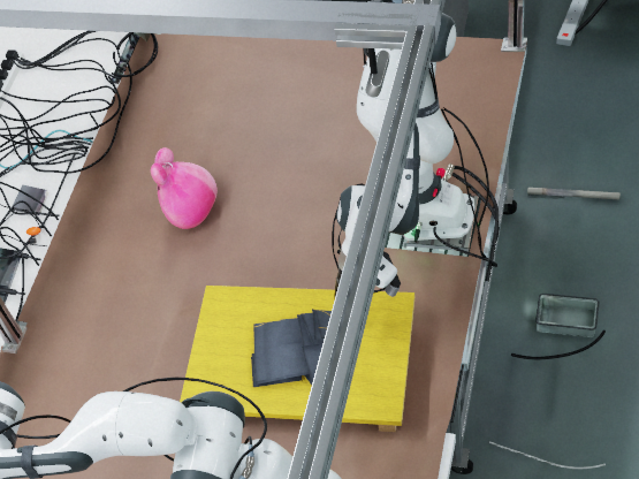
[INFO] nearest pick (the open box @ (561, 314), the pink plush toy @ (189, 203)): the pink plush toy
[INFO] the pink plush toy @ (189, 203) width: 0.19 meters
